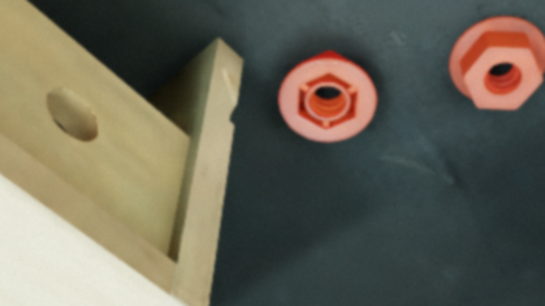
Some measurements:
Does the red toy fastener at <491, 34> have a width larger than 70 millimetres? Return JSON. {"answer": false}
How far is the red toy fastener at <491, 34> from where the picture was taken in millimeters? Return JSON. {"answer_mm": 302}
